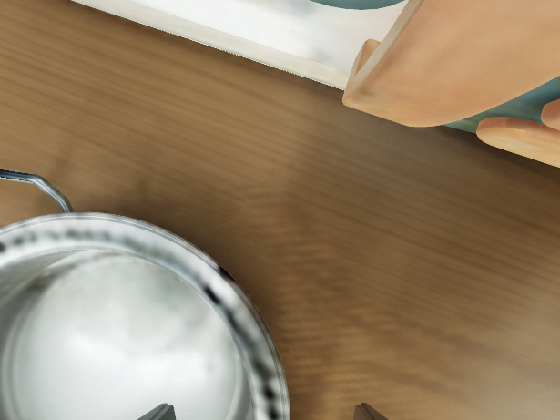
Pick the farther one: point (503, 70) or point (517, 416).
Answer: point (517, 416)
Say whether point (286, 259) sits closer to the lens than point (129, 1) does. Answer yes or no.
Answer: No.
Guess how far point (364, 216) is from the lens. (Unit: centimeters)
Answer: 12.9
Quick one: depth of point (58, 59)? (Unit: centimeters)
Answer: 12.8
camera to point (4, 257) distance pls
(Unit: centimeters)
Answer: 9.6
